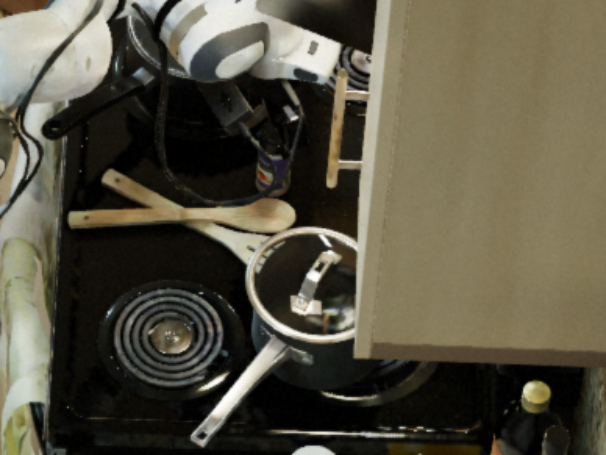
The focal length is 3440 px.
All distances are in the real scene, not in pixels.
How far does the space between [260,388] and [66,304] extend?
0.913 feet

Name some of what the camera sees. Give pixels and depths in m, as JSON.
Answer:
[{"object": "cabinet door", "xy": [388, 28], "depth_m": 3.330}, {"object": "towel", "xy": [25, 347], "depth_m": 4.475}, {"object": "glass lid", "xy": [288, 277], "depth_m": 4.319}, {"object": "stove burner coil", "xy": [171, 343], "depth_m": 4.407}, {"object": "dark grey pot", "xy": [303, 358], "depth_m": 4.304}]

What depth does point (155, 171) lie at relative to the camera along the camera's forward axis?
180.55 inches

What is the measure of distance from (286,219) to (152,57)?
0.922ft

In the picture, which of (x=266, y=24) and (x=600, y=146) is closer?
(x=600, y=146)

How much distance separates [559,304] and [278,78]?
0.759 metres

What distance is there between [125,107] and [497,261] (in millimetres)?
1123

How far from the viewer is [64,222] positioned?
4522mm

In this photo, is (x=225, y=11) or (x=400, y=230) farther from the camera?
(x=225, y=11)

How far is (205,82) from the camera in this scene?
4.236m

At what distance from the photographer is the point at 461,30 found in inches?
131.13

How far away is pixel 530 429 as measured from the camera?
418.2 cm

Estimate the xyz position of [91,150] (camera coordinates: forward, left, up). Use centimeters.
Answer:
(460.1, 28.3, 10.2)

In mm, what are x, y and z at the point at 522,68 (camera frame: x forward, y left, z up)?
(3375, -215, 156)

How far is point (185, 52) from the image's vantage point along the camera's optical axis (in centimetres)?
420.3

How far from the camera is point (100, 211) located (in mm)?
4521

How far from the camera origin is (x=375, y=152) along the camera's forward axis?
3.487 meters

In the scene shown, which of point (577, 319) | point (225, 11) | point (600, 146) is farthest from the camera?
point (225, 11)
